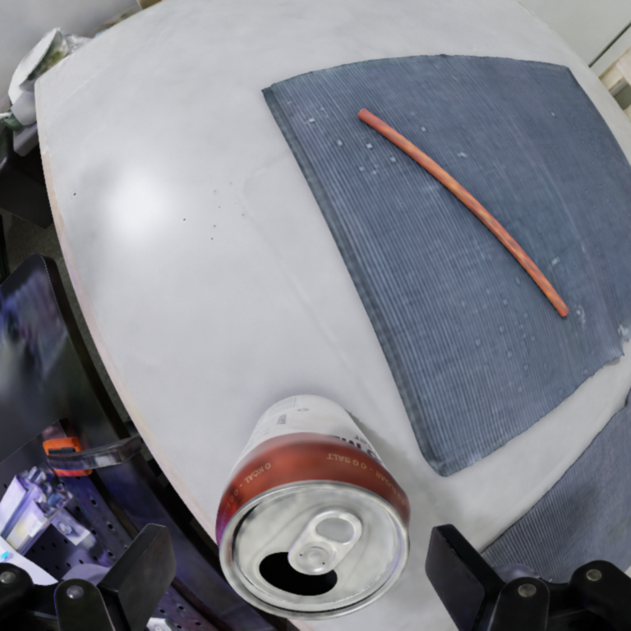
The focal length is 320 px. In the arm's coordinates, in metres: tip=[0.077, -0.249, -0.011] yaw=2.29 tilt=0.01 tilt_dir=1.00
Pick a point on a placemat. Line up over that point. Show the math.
Placemat: pixel (606, 496)
Going straight down, the gripper lands at: (300, 456)
Error right in the image ≈ 0.323 m
Error up in the image ≈ -0.105 m
Image right, in the arm's axes = (cos(yaw), sin(yaw)) = (cos(2.29), sin(2.29)) = (-0.659, 0.752)
Image up, in the arm's axes = (-sin(yaw), cos(yaw)) = (-0.752, -0.659)
Move = error right × image right + error up × image up = 0.323 × (-0.659, 0.752) + (-0.105) × (-0.752, -0.659) = (-0.134, 0.312) m
Goal = tip + move = (0.077, -0.249) + (-0.134, 0.312) = (-0.057, 0.063) m
Distance to move = √((-0.134)² + 0.312²) = 0.340 m
Lined up already (within 0.02 m)? 0.340 ≥ 0.02, so no
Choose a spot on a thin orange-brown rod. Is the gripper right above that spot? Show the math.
Thin orange-brown rod: pixel (424, 158)
Going straight down, the gripper lands at: (300, 456)
Error right in the image ≈ 0.089 m
Error up in the image ≈ 0.201 m
Image right, in the arm's axes = (cos(yaw), sin(yaw)) = (cos(2.29), sin(2.29)) = (-0.659, 0.752)
Image up, in the arm's axes = (-sin(yaw), cos(yaw)) = (-0.752, -0.659)
Move = error right × image right + error up × image up = 0.089 × (-0.659, 0.752) + 0.201 × (-0.752, -0.659) = (-0.210, -0.066) m
Goal = tip + move = (0.077, -0.249) + (-0.210, -0.066) = (-0.133, -0.315) m
Distance to move = √((-0.210)² + (-0.066)²) = 0.220 m
Lined up (within 0.02 m)? 0.220 ≥ 0.02, so no
